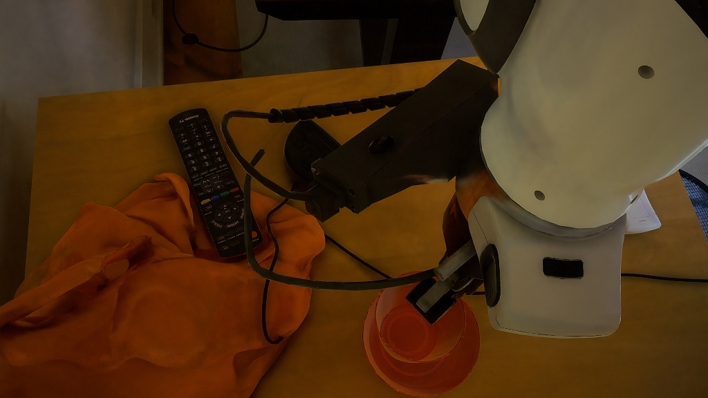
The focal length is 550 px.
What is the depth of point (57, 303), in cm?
51.0
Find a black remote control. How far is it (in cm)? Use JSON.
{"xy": [198, 163], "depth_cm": 64.3}
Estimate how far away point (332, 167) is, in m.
0.330
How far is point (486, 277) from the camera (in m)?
0.296
